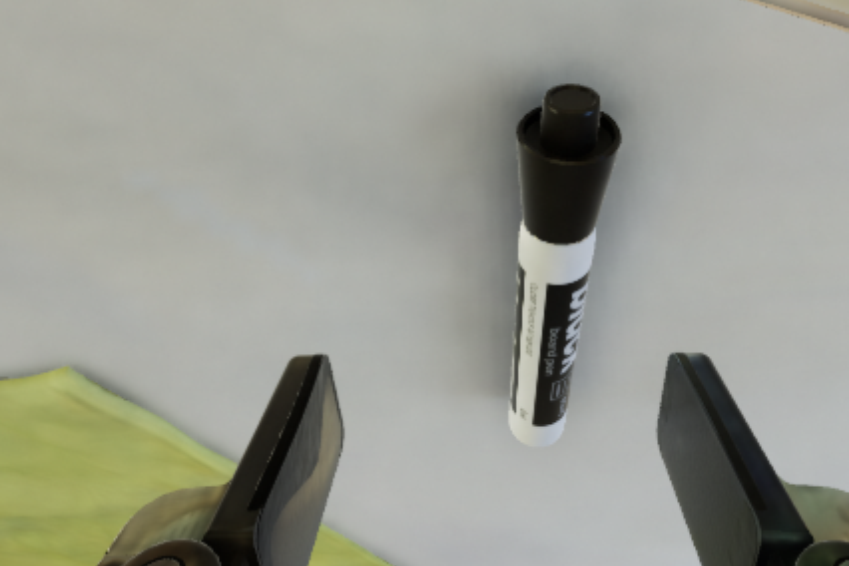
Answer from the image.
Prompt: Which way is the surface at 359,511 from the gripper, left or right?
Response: Left

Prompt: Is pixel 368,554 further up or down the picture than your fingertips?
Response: Down

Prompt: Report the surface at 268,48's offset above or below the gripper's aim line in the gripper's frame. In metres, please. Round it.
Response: Up 0.06 m

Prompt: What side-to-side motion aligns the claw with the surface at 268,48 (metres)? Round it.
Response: Left 0.04 m

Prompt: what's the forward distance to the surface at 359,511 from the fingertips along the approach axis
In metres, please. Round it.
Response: About 0.10 m

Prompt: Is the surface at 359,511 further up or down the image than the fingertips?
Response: Down

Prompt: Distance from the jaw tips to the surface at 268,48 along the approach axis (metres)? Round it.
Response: About 0.02 m

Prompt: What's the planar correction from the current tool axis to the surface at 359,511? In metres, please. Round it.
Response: Left 0.06 m and down 0.16 m

